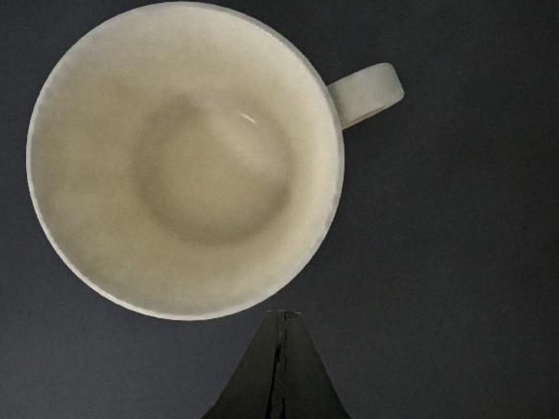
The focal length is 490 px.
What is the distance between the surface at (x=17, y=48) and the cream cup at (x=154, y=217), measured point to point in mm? 91mm.
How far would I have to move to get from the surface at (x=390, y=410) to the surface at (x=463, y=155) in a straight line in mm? 111mm.
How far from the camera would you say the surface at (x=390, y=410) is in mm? 209mm.
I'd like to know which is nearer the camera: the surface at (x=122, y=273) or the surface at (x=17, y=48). The surface at (x=122, y=273).
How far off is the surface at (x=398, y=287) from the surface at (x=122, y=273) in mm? 113mm.
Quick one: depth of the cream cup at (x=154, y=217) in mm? 193mm.
